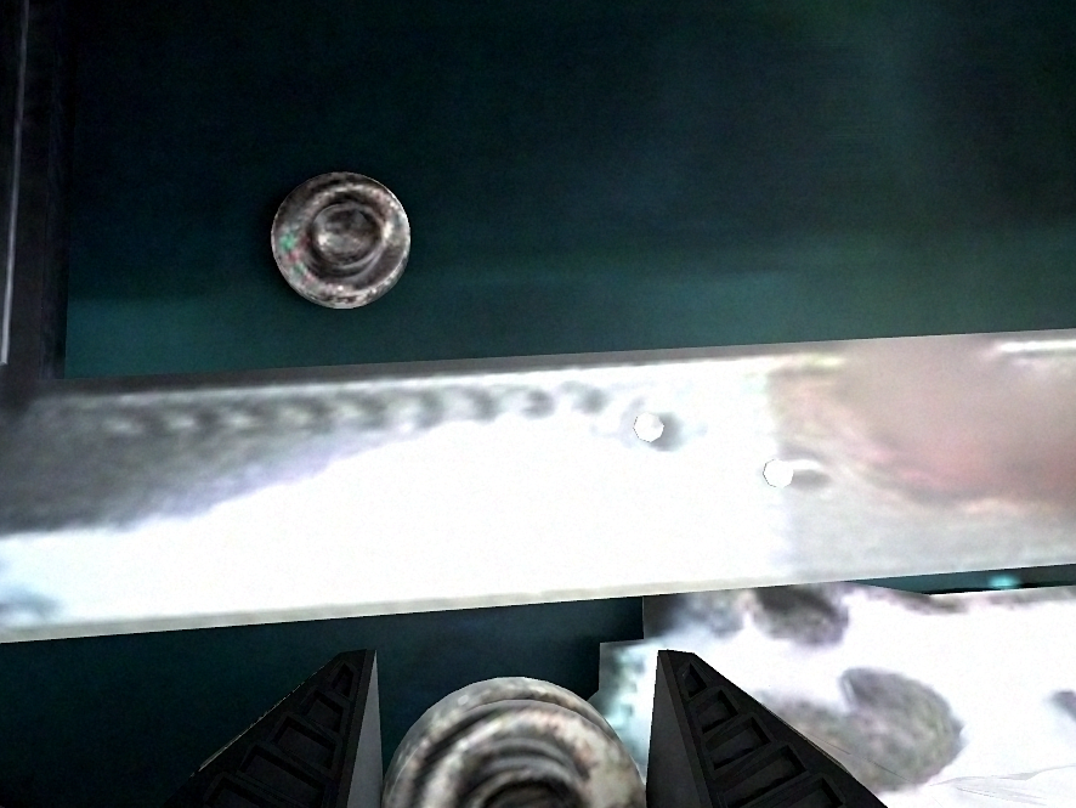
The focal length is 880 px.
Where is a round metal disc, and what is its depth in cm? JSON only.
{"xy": [345, 233], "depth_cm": 22.6}
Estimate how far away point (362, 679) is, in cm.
10.3
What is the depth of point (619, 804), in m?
0.114
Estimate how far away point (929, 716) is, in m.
0.183
